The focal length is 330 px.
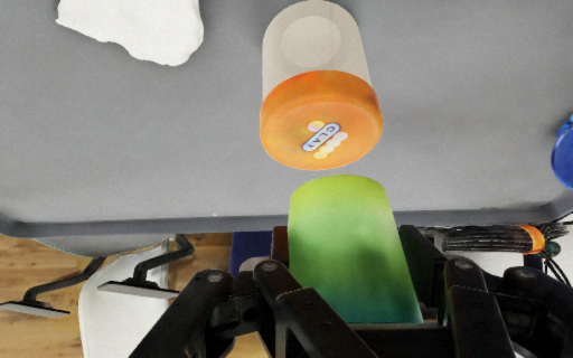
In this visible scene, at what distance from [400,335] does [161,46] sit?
21.5 cm

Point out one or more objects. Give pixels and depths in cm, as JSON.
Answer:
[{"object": "translucent jar", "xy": [335, 45], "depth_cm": 18.8}]

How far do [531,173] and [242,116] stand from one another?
36.8cm

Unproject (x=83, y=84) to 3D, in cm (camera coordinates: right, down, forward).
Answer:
(-16.1, -7.5, 26.4)

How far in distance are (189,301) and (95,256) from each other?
1553 mm

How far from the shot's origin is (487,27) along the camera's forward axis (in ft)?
0.766

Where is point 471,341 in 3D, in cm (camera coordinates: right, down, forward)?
(4.4, 3.8, 7.8)

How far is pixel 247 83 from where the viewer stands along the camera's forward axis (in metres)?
0.270

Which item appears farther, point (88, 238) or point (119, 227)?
point (88, 238)

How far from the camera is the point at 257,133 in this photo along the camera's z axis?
326mm

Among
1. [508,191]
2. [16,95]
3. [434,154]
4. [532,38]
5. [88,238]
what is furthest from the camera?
[88,238]

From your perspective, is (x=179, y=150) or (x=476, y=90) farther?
(x=179, y=150)

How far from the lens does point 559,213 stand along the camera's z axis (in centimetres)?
48.3

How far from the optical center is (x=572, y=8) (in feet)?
0.733

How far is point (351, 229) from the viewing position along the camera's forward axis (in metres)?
0.142

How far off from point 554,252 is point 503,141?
26.7cm

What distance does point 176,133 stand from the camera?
1.055 feet

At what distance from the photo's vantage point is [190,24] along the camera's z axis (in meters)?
0.207
